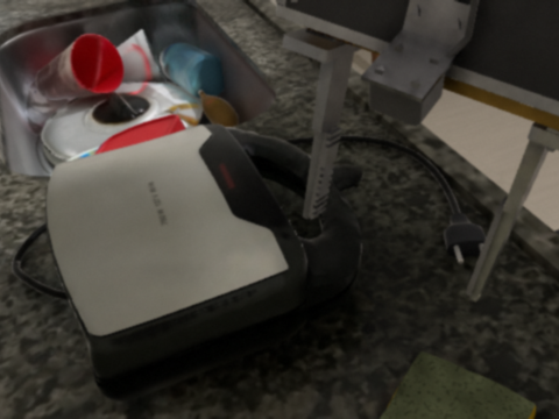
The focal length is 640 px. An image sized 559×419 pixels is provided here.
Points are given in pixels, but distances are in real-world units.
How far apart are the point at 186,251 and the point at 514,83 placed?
234 mm

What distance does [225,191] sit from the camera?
45.2cm

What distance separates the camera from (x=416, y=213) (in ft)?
1.75

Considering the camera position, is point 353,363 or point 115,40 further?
point 115,40

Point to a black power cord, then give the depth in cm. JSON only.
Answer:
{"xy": [465, 238], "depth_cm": 47.7}

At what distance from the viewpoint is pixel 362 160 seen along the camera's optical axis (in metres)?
0.60

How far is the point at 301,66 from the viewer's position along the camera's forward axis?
77.5 cm

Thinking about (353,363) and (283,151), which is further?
(283,151)

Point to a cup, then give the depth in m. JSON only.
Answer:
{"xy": [86, 76], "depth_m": 1.013}

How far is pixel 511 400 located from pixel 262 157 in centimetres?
27.8

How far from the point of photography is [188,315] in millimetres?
380

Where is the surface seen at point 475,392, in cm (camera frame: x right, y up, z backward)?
(11.5, -10.7, -36.7)

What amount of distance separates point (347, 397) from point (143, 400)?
0.13 m

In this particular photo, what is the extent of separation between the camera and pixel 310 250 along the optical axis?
16.70 inches

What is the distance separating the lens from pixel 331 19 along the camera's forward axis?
28.6 cm

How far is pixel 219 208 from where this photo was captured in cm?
43.6

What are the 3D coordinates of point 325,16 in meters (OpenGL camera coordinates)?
(0.021, 0.087, -0.287)

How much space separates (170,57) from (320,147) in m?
0.71

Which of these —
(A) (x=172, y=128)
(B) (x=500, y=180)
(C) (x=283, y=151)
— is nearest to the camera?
(C) (x=283, y=151)

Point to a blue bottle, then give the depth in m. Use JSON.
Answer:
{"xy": [207, 77], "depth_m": 0.938}
